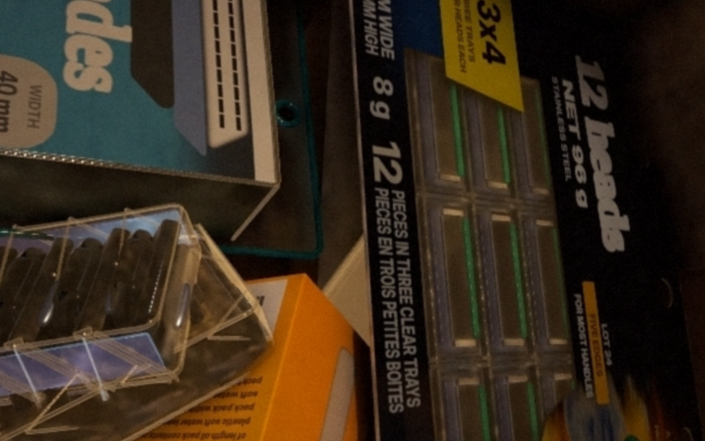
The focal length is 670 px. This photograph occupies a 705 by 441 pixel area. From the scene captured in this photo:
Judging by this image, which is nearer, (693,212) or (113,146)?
(113,146)

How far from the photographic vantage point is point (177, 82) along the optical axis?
15.1 centimetres

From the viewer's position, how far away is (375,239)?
0.549 ft

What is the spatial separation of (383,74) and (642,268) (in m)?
0.112

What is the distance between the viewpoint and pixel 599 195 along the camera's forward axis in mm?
219

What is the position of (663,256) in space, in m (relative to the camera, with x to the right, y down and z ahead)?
(0.107, 0.013, 0.230)

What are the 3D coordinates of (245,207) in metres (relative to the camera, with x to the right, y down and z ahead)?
(-0.026, -0.003, 0.163)

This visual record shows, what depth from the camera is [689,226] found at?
22.7 centimetres

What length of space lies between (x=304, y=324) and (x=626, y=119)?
15.3 centimetres

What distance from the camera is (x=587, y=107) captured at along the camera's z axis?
0.748 feet

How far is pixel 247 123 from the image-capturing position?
0.508ft

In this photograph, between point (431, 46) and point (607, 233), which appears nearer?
point (431, 46)

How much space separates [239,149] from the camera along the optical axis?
151mm

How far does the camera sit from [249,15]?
167mm

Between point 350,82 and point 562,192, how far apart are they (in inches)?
2.95

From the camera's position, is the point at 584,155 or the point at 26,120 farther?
the point at 584,155
